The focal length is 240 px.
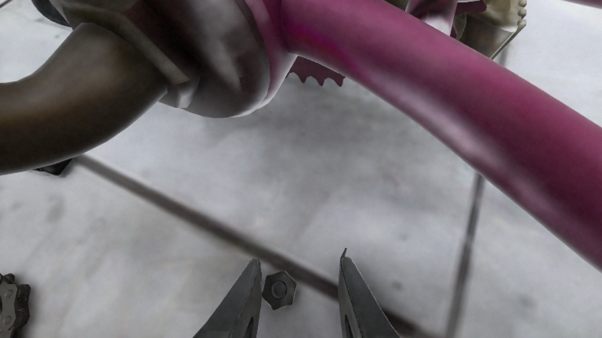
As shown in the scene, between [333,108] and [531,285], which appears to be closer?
[531,285]

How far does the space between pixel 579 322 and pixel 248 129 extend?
182mm

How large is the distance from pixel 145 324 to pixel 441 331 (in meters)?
0.130

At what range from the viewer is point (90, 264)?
12.0 centimetres

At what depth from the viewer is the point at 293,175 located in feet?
0.445

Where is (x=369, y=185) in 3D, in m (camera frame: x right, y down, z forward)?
(0.038, 0.009, 0.131)

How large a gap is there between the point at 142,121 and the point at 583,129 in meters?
0.190

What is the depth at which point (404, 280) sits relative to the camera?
11.1 cm

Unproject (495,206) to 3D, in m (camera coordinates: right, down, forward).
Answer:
(0.101, 0.019, 0.124)

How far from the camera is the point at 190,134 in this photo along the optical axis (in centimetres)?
15.0

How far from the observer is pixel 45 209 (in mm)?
133

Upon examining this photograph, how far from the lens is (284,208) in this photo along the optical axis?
5.03 inches

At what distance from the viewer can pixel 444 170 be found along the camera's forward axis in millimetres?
133

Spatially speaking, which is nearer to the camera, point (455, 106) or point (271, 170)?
point (455, 106)

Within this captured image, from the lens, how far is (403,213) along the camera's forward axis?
124 millimetres

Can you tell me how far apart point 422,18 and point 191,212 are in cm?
12.7

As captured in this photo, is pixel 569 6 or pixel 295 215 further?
pixel 569 6

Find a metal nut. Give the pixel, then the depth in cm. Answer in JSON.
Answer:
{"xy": [281, 277], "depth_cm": 10.7}
